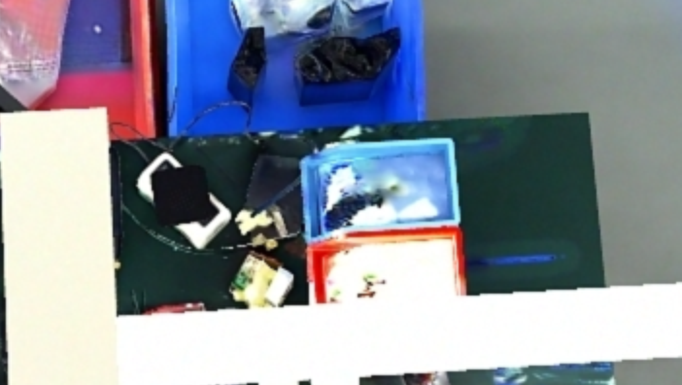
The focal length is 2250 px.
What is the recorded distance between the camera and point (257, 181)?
13.521 feet

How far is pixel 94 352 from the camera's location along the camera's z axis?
2898 mm

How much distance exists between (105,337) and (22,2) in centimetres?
178.4

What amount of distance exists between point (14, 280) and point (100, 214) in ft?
0.458

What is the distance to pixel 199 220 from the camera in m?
4.063

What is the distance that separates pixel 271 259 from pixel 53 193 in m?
1.158

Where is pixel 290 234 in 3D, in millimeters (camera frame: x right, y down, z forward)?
(-92, 76, 4105)

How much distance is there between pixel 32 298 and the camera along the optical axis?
9.544 ft

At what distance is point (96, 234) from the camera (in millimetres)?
2932

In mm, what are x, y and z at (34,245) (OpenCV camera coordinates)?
(-399, 69, 2924)

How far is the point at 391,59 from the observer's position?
4.433 meters

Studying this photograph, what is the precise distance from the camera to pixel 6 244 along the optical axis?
2923 mm

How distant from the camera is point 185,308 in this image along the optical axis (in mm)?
4033

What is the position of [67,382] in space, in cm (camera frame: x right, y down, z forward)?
(-35.1, 24.3, 288.7)

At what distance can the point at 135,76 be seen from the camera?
4.525 metres
